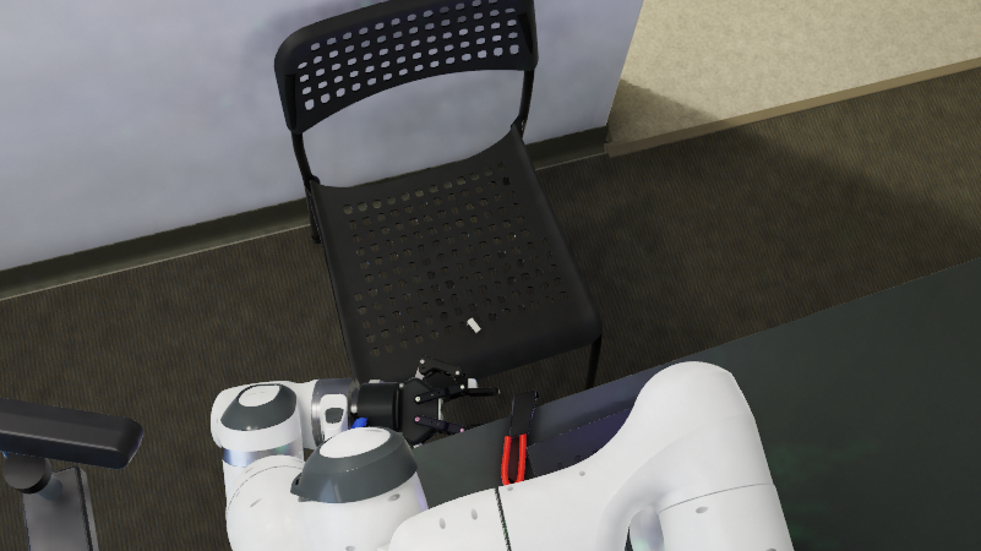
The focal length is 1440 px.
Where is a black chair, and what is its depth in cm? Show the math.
Location: (485, 345)
Edge pixels: (312, 231), (541, 182)
Size in the image = sqrt((541 - 312)^2 + (231 - 182)^2) = 234 px
Real size: about 35.4 cm
Depth = focal length * real size / size in the image = 1440 * 35.4 / 234 = 217.8 cm
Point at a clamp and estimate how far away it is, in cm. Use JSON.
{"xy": [523, 419], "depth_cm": 169.2}
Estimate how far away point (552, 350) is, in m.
2.110
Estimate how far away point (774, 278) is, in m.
2.621
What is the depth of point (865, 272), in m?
2.637
